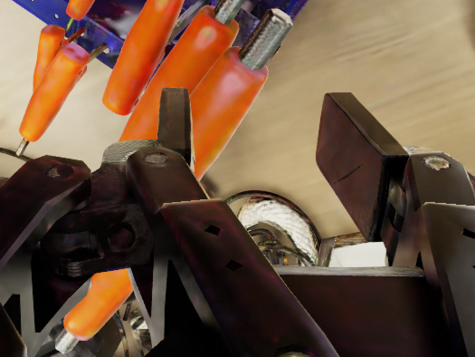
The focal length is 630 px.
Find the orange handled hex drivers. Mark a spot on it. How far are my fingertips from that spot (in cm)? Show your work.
Where the fingertips would meet: pixel (253, 120), depth: about 17.2 cm
Orange handled hex drivers: pixel (213, 122), depth: about 23.7 cm
Forward = object depth - fingertip depth = 23.7 - 17.2 = 6.5 cm
Right of the fingertips: about -0.5 cm
Down from the fingertips: about 0.4 cm
Distance = sqrt(forward^2 + right^2 + down^2) = sqrt(6.5^2 + (-0.5)^2 + 0.4^2) = 6.5 cm
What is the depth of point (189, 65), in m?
0.259
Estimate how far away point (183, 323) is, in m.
0.089
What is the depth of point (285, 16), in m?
0.222
